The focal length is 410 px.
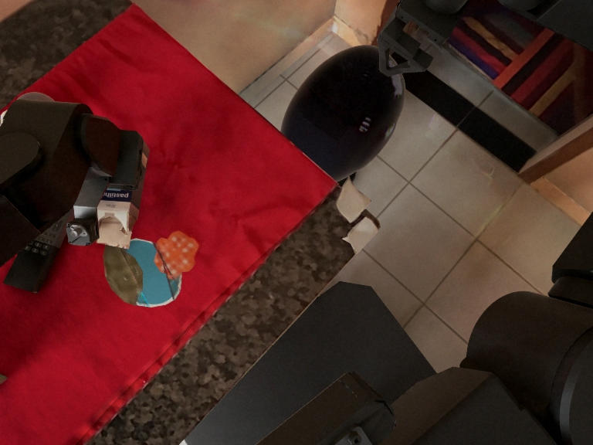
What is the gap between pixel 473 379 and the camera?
0.314 metres

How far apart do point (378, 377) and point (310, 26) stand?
1211 mm

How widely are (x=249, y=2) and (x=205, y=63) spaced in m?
0.205

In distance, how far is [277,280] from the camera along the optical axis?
0.588 meters

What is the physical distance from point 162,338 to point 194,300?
64 mm

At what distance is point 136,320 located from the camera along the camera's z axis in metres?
0.562

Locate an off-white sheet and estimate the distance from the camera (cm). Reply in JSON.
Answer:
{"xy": [355, 205], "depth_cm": 62.5}

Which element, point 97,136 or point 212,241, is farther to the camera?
point 212,241

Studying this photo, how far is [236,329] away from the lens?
567 millimetres

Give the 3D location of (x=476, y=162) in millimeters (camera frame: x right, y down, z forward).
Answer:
(659, -220, 1497)

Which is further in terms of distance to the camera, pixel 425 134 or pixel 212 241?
pixel 425 134

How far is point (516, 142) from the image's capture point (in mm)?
1527

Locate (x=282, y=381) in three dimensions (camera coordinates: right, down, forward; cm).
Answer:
(-3.6, 40.3, 103.4)

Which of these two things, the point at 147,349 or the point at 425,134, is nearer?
the point at 147,349

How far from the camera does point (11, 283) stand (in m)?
0.551

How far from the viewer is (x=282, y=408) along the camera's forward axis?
101.7cm

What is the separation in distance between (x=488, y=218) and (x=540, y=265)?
9.15 inches

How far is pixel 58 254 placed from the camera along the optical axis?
0.582m
